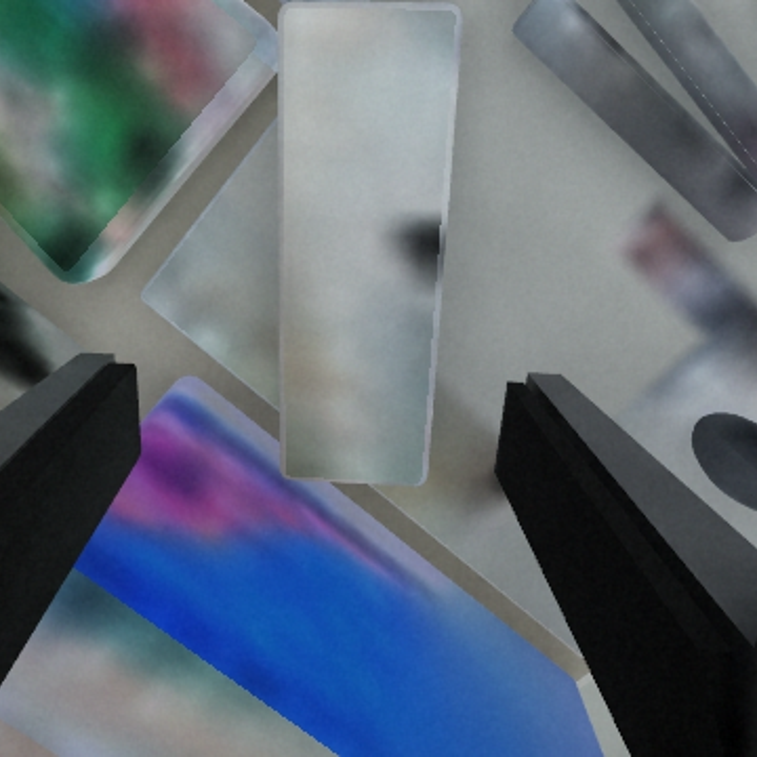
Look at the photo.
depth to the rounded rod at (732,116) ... 13.5 centimeters
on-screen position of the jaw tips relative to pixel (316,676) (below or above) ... above
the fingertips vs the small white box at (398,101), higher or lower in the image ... lower
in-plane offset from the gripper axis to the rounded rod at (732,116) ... right by 8.3 centimeters; up by 3.6 centimeters
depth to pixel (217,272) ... 16.1 centimeters
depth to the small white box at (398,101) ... 13.2 centimeters
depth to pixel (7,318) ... 16.0 centimeters
